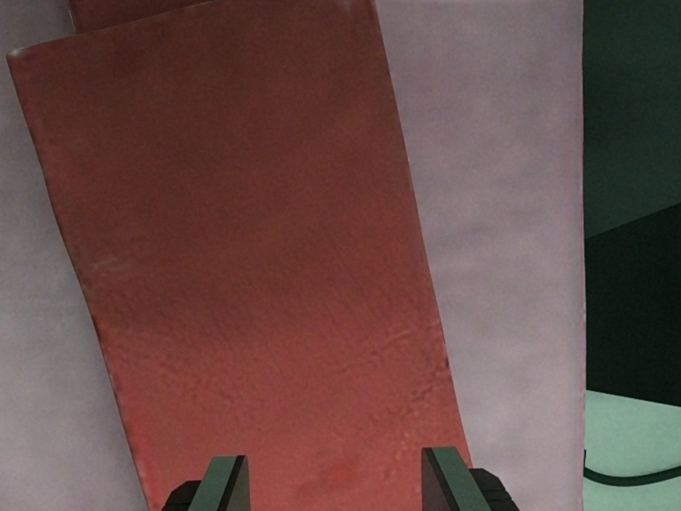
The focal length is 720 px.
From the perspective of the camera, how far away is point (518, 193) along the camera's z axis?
349 mm

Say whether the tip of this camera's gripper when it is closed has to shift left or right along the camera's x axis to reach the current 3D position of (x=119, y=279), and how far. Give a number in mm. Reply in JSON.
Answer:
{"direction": "left", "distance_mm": 71}

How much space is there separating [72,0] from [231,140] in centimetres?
12.7

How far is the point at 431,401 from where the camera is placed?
0.842 ft

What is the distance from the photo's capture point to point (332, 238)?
24.0 cm

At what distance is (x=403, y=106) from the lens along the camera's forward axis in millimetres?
352

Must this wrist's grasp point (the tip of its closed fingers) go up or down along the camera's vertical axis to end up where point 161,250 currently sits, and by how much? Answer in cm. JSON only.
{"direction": "up", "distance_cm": 5.3}

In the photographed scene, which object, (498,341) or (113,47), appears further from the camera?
(498,341)

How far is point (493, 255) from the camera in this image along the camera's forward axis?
345 mm

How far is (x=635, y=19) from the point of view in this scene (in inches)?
37.67

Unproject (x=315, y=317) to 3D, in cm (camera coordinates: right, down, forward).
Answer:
(-0.9, 2.1, 24.5)

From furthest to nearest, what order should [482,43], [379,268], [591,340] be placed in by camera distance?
[591,340] > [482,43] > [379,268]

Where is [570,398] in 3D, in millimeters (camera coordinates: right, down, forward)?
(108, 67, 338)

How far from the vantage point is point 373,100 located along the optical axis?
233 millimetres

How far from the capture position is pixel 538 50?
358mm

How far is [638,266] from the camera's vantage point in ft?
1.825

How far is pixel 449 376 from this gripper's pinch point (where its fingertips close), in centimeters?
11.6

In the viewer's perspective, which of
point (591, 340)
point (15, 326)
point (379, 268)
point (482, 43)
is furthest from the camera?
point (591, 340)

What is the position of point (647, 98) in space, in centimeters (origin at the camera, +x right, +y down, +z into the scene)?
(40.4, -20.6, 94.4)

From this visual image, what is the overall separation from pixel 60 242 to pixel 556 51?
25.9 cm

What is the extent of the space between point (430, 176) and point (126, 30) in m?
0.171

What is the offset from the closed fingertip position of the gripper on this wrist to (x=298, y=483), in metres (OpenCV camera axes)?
(-0.014, 0.030, 0.111)

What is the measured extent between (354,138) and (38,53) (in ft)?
0.329

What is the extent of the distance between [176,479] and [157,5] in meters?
0.192

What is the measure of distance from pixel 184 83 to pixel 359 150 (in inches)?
2.33

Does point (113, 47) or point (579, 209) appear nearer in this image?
point (113, 47)

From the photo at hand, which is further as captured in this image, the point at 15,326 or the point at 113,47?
the point at 15,326
